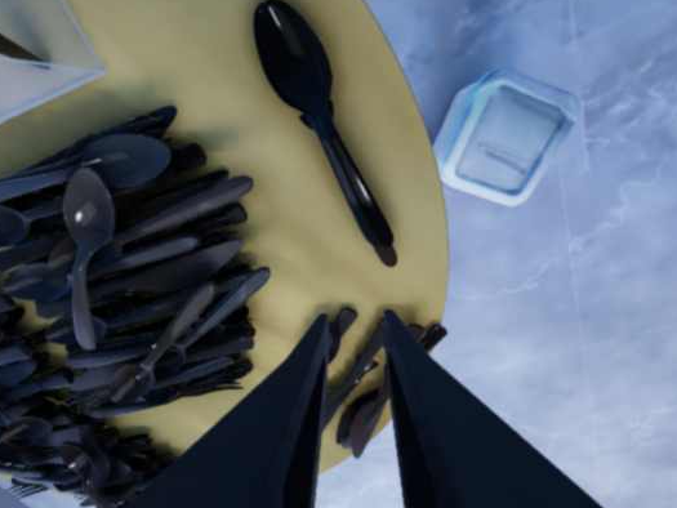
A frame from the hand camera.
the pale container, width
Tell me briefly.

The pale container is approximately 26.4 cm in width.

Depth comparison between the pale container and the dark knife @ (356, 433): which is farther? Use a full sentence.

Of the pale container and the dark knife @ (356, 433), the more remote from the camera is the pale container.

